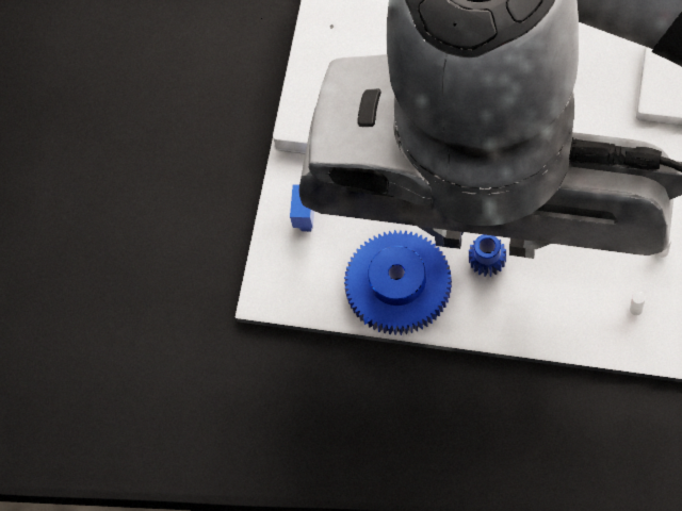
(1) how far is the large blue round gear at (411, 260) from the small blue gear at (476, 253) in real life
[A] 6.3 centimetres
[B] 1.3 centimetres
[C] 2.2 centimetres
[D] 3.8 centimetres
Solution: D
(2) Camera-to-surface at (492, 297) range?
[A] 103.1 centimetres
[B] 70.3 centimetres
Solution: A
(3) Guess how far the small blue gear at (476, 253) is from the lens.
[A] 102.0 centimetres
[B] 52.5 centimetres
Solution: A
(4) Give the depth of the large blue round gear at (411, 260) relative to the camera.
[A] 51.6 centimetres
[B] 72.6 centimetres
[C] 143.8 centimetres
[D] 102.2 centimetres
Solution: D
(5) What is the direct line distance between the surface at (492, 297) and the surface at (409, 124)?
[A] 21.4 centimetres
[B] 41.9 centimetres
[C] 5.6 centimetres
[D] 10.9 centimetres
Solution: A
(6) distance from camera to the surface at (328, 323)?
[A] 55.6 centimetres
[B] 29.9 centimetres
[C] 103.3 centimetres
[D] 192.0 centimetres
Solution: C
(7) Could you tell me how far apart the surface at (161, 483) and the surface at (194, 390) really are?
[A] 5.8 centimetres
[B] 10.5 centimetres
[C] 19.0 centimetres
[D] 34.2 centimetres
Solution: A
